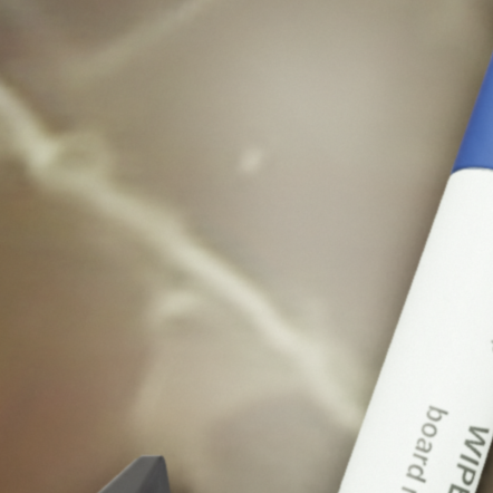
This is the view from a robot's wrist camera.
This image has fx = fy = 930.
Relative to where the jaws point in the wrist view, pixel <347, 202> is 20 mm up.
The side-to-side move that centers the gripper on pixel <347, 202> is 7 mm to the left.
